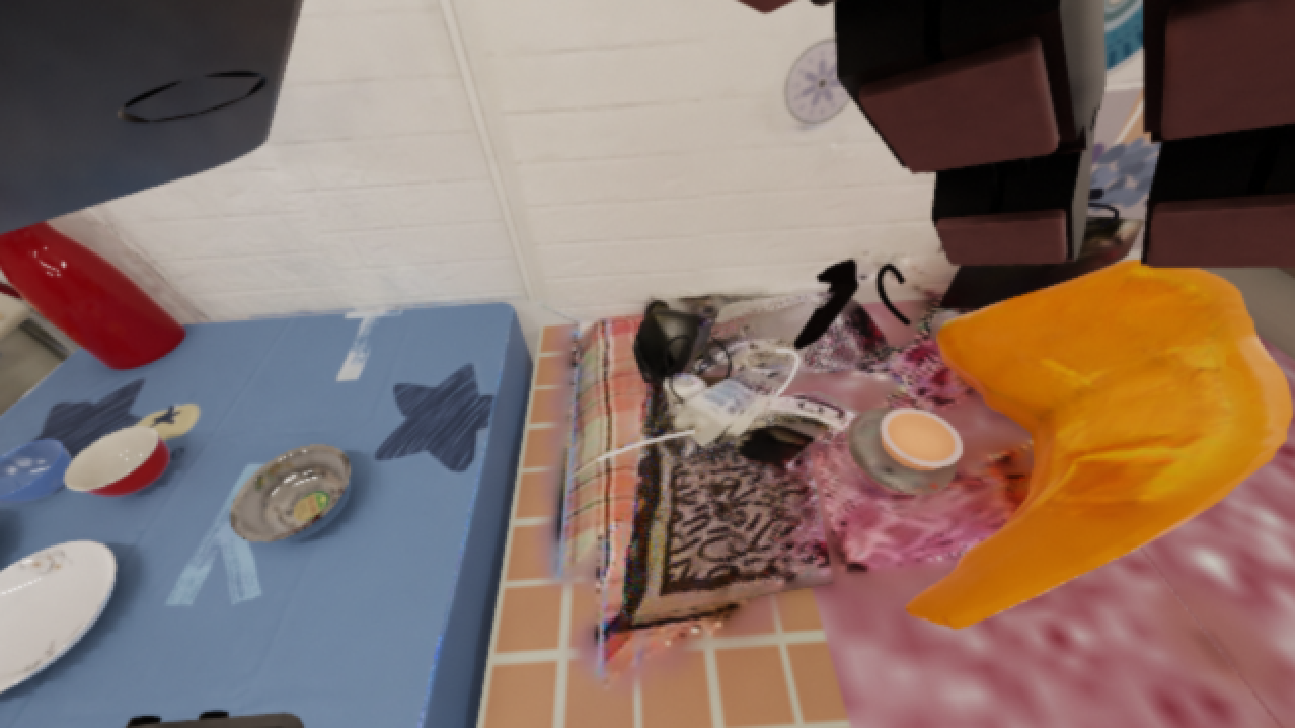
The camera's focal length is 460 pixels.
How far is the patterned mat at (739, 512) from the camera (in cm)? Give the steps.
Actual span ≈ 28.2 cm
Endpoints: (630, 531), (818, 499)
Span in pixels = √((818 - 630)² + (531 - 499)²) = 191 px
Depth = focal length × actual span / span in pixels = 460 × 28.2 / 191 = 67.9 cm
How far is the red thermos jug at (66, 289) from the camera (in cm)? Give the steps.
Actual span ≈ 13.1 cm
Endpoints: (47, 320), (92, 249)
Span in pixels = √((92 - 47)² + (320 - 249)²) = 84 px
Depth = focal length × actual span / span in pixels = 460 × 13.1 / 84 = 71.7 cm
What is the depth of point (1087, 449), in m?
0.602
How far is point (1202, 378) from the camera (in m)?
0.577
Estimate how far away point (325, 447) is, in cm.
64.2
